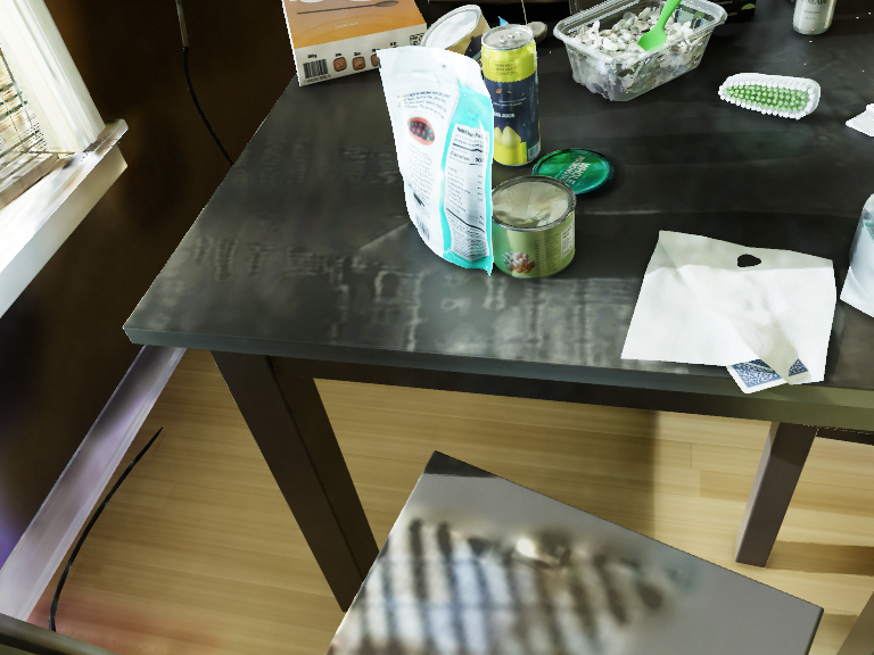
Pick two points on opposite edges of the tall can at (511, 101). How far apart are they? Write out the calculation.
True size ≈ 15.0 cm
Opposite edges: (506, 25), (516, 165)
Size in the image = √((516 - 506)² + (165 - 25)²) = 140 px
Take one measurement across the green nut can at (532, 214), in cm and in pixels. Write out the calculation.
True size ≈ 10.5 cm
Opposite edges: (531, 278), (534, 175)
Size in the image = √((534 - 531)² + (278 - 175)²) = 103 px
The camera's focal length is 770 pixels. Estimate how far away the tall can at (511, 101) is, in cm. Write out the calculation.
Depth = focal length · true size / size in the image = 770 · 15.0 / 140 = 82.5 cm
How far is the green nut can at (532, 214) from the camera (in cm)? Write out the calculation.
Depth = focal length · true size / size in the image = 770 · 10.5 / 103 = 78.5 cm
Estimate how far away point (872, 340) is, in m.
0.640
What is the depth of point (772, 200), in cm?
78.2
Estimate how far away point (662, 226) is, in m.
0.777
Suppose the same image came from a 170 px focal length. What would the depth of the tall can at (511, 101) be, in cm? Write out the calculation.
Depth = focal length · true size / size in the image = 170 · 15.0 / 140 = 18.2 cm
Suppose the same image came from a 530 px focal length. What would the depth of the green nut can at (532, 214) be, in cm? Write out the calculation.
Depth = focal length · true size / size in the image = 530 · 10.5 / 103 = 54.0 cm
